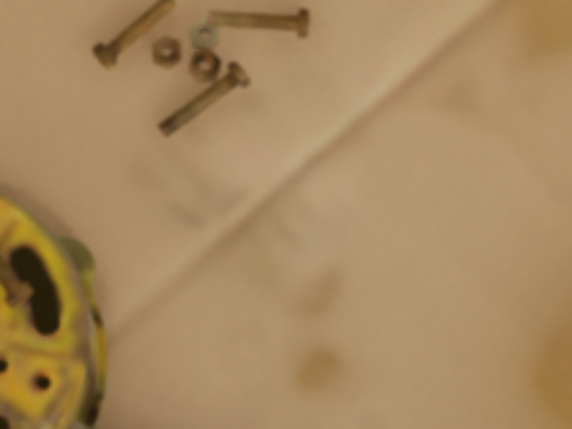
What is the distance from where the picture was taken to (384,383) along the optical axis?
117.6 cm

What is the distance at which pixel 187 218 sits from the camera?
1.184 meters

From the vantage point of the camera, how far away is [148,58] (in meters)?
1.194

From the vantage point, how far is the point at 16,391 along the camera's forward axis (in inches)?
44.82

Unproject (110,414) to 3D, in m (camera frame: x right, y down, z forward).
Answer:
(-0.041, 0.047, 1.171)

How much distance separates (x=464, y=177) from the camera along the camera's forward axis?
1190 millimetres

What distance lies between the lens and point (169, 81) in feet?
3.913

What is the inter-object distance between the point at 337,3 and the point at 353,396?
0.097 m

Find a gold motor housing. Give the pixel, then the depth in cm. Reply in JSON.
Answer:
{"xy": [6, 404], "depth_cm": 113.8}

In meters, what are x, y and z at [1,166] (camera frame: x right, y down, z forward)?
(-0.067, -0.011, 1.185)

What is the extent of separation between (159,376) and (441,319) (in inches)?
2.68

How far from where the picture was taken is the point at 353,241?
1.184 meters

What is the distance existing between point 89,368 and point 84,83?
0.075m

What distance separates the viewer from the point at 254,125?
46.88 inches
